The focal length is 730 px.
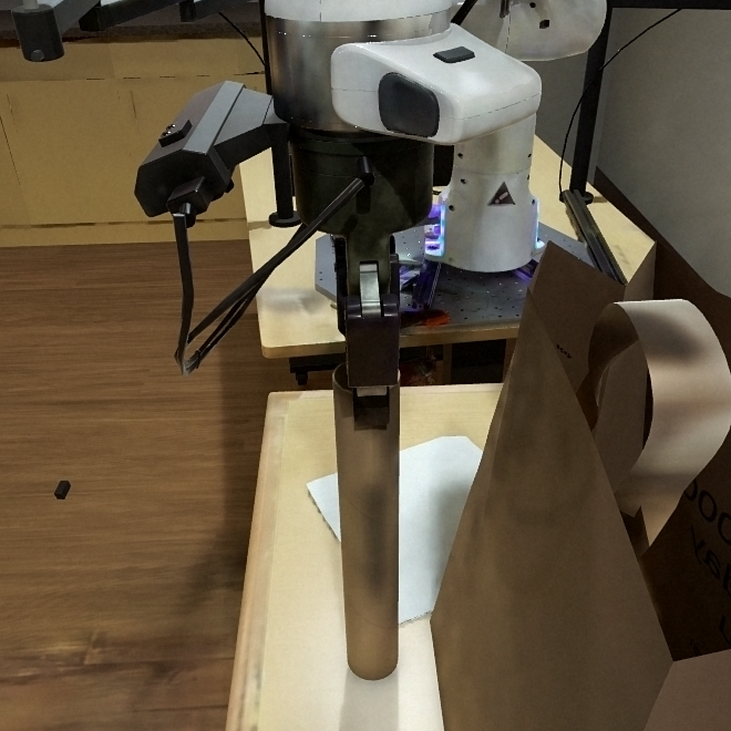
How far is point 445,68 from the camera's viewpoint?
30.6cm

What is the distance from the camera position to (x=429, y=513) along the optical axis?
740 millimetres

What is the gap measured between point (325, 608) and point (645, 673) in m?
0.470

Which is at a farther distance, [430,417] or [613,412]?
[430,417]

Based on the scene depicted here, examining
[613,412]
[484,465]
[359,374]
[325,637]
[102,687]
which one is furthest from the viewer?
[102,687]

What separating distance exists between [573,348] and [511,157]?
61.3 cm

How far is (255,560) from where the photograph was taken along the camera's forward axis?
696 millimetres

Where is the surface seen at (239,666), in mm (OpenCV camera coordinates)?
(-104, 249, 602)

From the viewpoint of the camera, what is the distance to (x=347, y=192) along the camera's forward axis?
0.327 meters

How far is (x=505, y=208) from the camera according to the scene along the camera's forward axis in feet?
3.367

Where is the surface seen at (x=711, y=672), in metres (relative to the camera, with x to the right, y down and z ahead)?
(0.095, 0.085, 0.201)

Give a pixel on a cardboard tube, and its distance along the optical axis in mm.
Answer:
(372, 480), 474 mm

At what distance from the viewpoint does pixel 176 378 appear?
2.356m

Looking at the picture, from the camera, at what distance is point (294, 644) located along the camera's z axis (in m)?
0.617

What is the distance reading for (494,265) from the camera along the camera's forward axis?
3.469 ft

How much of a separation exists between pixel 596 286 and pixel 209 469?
1.692 metres

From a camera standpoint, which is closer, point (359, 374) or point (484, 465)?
point (359, 374)

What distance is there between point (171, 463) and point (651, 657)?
75.06 inches
